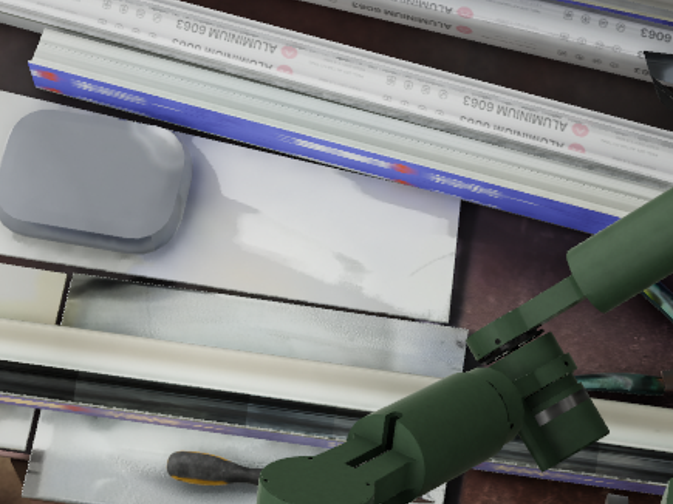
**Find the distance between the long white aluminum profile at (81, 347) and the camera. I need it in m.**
2.34 meters.

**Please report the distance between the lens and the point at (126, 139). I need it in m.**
Somewhere near 2.39 meters.

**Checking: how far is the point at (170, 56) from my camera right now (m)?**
Estimated at 2.46 meters.

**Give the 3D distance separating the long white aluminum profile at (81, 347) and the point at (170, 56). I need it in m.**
That's roughly 0.34 meters.

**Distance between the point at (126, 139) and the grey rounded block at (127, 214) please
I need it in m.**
~0.09 meters

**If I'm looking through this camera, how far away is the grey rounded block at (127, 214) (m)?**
I'd estimate 2.36 meters.

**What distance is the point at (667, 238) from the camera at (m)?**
Its depth is about 1.90 meters.

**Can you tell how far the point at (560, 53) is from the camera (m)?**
The depth is 2.47 meters.

